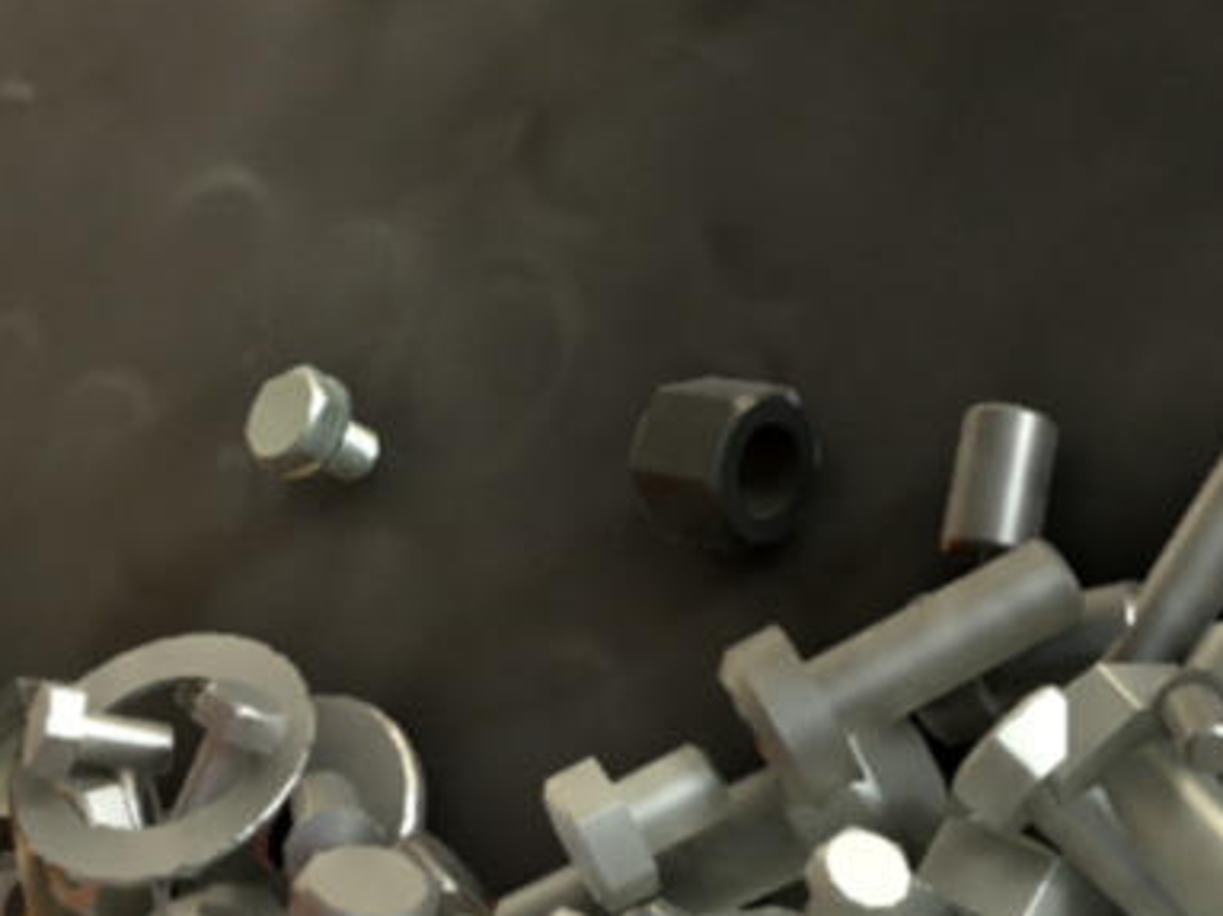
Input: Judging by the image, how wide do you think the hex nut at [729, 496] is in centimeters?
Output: 1.6
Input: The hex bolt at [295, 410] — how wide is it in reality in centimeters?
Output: 1.1
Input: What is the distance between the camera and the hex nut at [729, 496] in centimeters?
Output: 17.8
